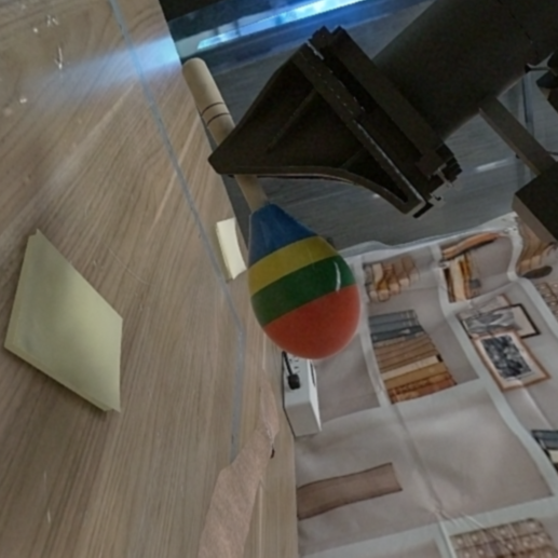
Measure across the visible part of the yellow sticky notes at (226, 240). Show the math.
True size ≈ 7.6 cm
Opposite edges: (221, 221), (236, 275)
Apparent size = √((236 − 221)² + (275 − 221)²) = 56 px
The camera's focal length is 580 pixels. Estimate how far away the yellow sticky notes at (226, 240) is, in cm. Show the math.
Distance = focal length × true size / apparent size = 580 × 7.6 / 56 = 78.7 cm
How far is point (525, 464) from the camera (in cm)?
76.4
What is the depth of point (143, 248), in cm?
49.3
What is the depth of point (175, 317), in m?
0.529
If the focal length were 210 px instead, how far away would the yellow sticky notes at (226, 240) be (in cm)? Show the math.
Distance = focal length × true size / apparent size = 210 × 7.6 / 56 = 28.5 cm
